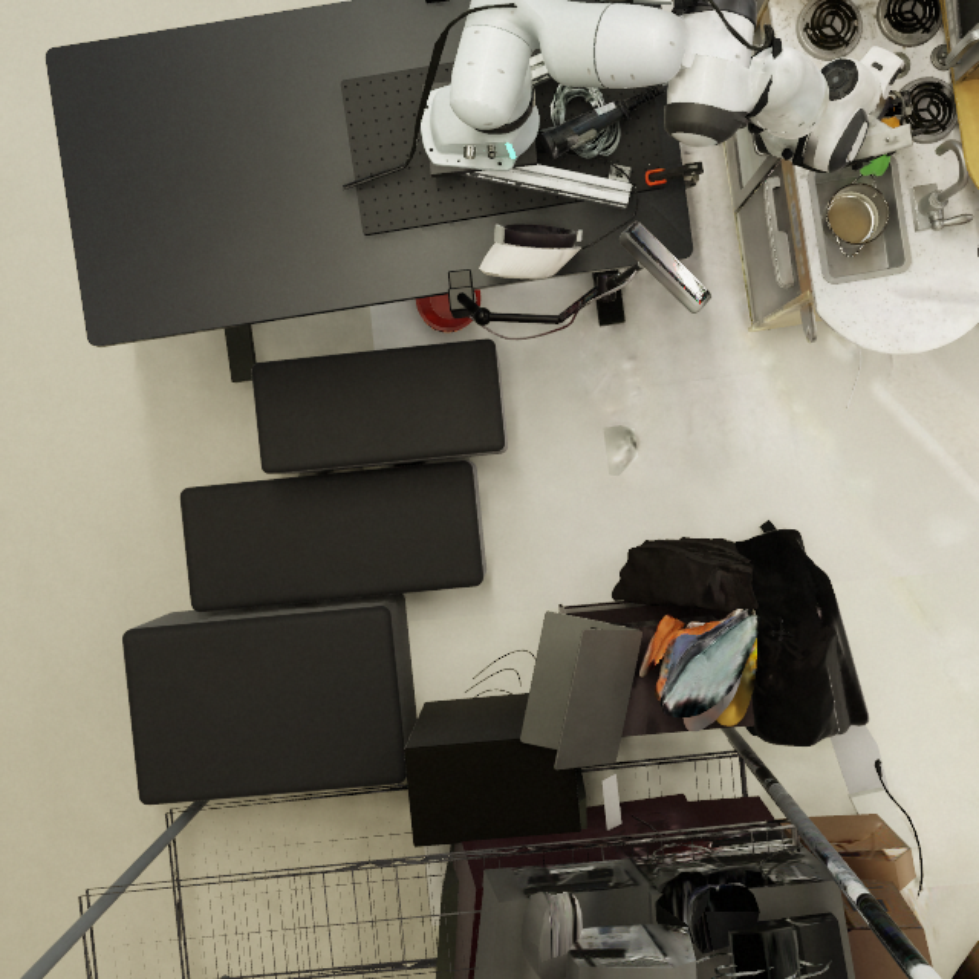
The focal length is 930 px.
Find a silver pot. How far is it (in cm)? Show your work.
Position in the image: (848, 221)
Edge pixels: (838, 191), (876, 238)
Span in pixels = sqrt((876 - 838)**2 + (238 - 191)**2) = 60 px
True span ~ 12.9 cm
Depth = focal length * true span / span in pixels = 930 * 12.9 / 60 = 199.9 cm
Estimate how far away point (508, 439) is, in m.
2.551
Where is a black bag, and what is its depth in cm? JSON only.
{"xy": [715, 578], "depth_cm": 216.0}
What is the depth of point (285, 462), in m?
2.185
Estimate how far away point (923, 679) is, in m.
2.522
